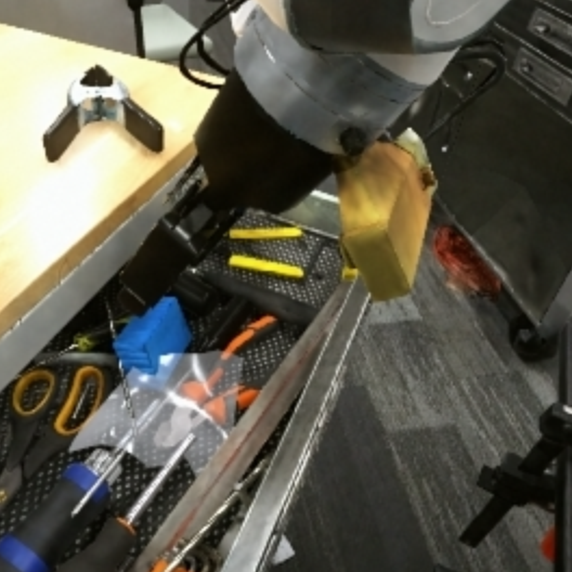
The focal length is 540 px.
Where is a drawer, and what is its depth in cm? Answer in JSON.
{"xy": [237, 544], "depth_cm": 30.1}
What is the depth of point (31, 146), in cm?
48.2
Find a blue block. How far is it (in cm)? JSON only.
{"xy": [170, 323], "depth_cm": 43.8}
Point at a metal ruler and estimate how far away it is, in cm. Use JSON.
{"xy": [250, 436], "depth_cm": 39.8}
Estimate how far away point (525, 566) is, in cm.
105.3
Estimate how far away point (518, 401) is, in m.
1.332
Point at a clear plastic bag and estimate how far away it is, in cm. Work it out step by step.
Pixel: (187, 393)
Edge pixels: (146, 465), (166, 355)
Size in the image = sqrt((166 - 146)**2 + (465 - 355)**2) = 112 px
Actual size ~ 8.5 cm
Distance = focal length * actual size / size in the image = 540 * 8.5 / 112 = 41.0 cm
